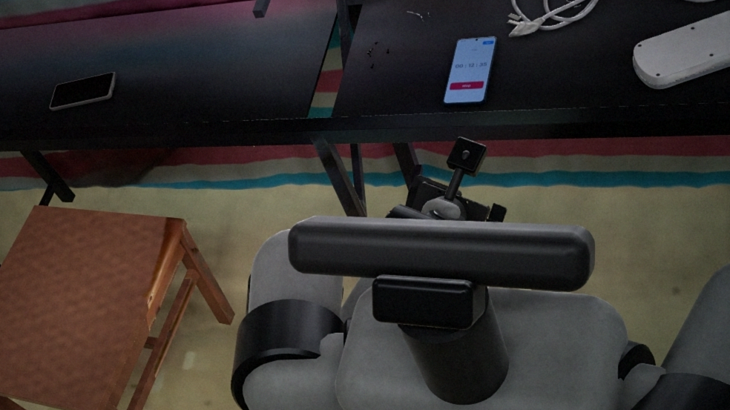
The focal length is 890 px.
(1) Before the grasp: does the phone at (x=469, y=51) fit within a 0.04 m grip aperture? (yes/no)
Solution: no
